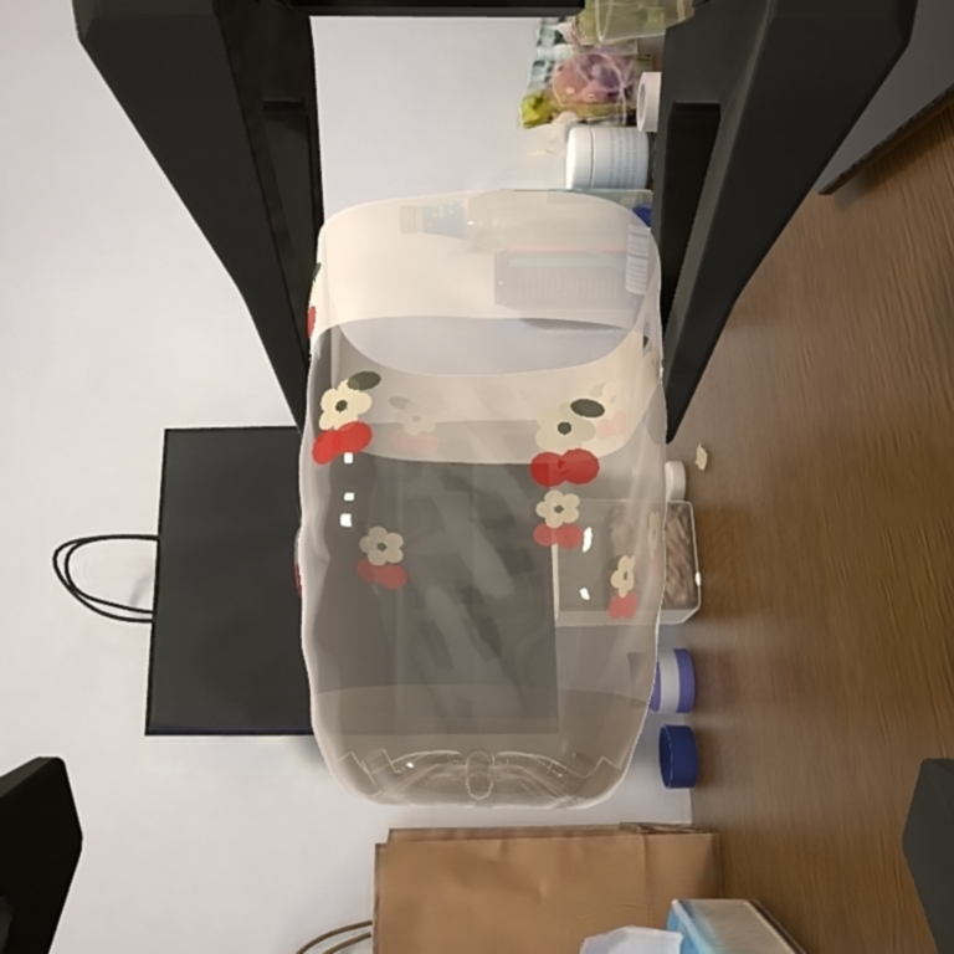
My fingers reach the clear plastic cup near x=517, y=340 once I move five millimetres to the right, forty-one millimetres up and fifty-five millimetres forward.
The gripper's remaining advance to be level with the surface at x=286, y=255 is sixty-two millimetres.
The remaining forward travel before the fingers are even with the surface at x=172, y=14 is forty-four millimetres.
